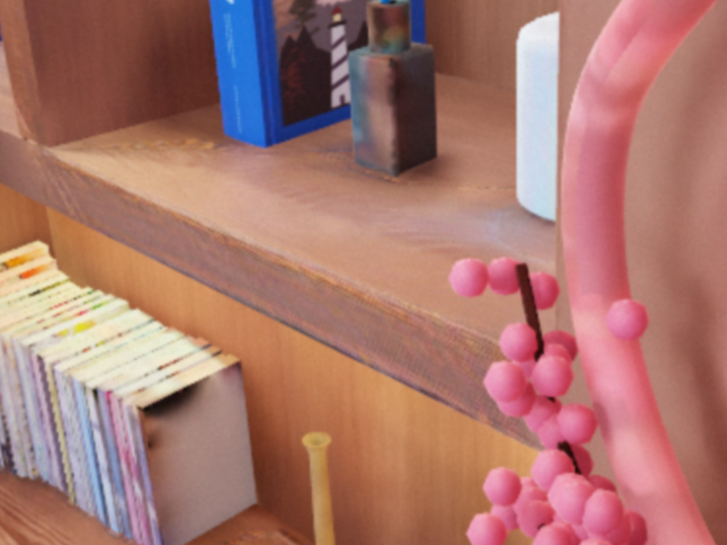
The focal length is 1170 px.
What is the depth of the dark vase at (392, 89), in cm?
70.6
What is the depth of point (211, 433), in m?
1.305
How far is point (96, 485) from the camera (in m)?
1.352
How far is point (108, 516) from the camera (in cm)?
136.6
